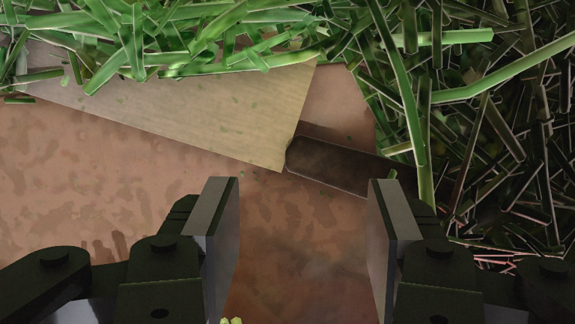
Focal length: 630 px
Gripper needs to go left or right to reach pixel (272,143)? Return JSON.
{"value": "left"}
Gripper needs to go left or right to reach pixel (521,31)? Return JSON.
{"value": "right"}
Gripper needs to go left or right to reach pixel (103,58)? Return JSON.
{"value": "left"}
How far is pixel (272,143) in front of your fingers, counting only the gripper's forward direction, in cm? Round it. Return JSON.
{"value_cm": 22}
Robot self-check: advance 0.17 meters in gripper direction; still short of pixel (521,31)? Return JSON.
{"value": true}
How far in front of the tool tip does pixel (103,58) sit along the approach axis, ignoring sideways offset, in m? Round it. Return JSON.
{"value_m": 0.21}
